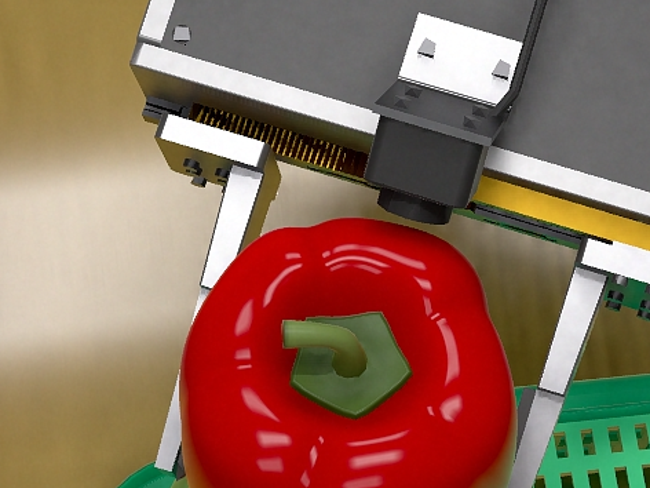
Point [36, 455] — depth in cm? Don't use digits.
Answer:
eighty-three centimetres
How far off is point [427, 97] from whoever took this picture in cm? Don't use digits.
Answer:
sixty-three centimetres
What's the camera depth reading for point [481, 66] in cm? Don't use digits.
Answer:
sixty-four centimetres
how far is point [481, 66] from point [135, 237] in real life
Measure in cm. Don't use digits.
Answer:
twenty-five centimetres
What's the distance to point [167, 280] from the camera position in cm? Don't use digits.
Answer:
eighty-six centimetres
